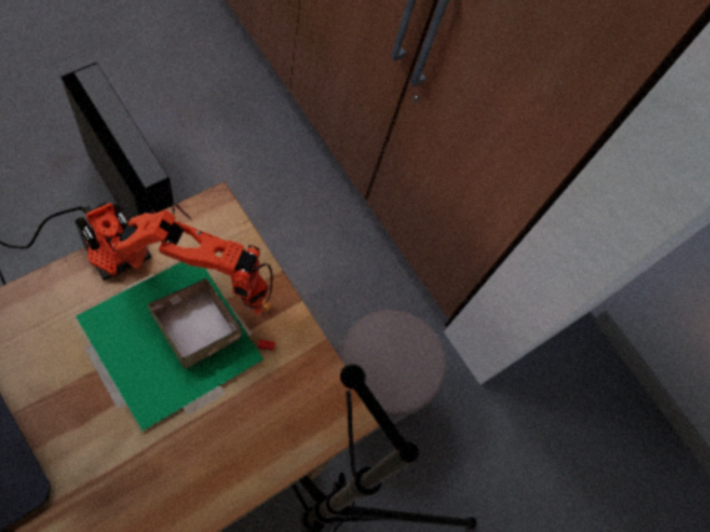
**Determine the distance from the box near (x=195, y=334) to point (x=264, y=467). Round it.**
approx. 28 centimeters

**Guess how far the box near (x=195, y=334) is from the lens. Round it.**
approx. 146 centimeters

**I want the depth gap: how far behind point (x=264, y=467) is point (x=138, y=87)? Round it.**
approx. 108 centimeters

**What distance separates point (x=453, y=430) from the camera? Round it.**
approx. 222 centimeters

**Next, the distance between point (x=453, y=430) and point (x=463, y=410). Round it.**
approx. 7 centimeters

